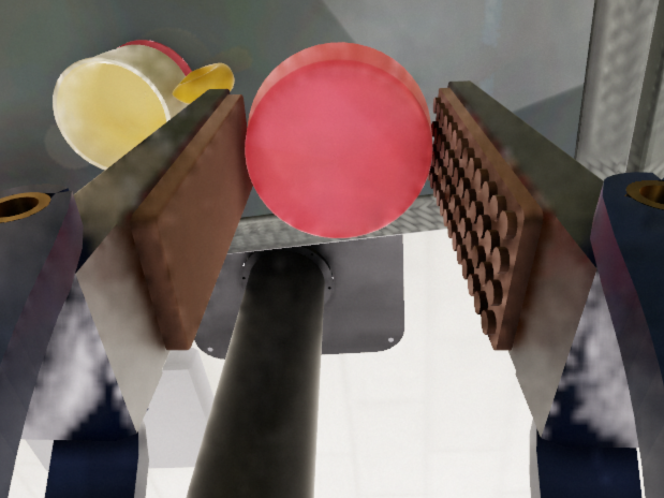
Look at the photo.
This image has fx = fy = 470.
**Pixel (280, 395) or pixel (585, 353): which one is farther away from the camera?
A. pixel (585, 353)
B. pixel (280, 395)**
B

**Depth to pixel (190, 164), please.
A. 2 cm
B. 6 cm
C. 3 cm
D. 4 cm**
B

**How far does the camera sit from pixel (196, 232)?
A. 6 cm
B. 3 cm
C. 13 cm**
A

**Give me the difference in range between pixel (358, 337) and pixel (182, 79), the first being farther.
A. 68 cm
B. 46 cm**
A

